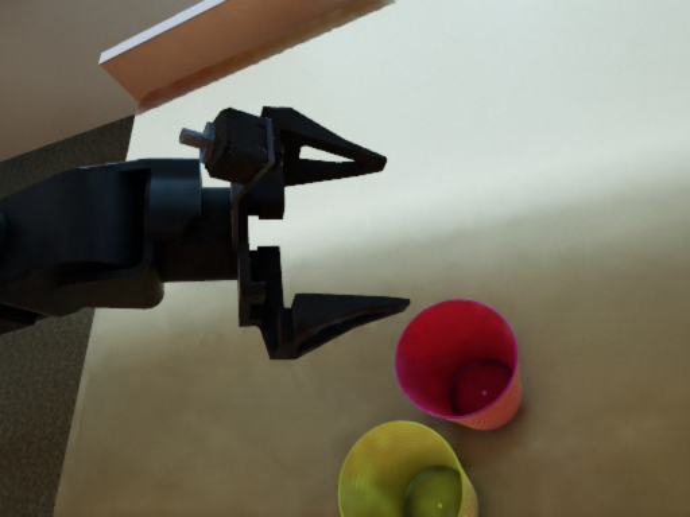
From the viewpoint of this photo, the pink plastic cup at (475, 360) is 0.42 meters away.
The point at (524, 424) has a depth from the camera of 0.39 meters.
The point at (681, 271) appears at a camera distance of 0.39 meters.
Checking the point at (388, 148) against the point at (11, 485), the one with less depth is the point at (388, 148).
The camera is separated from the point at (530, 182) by 0.48 meters.
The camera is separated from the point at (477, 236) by 0.48 meters.
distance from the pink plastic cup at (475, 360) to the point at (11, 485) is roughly 1.62 meters
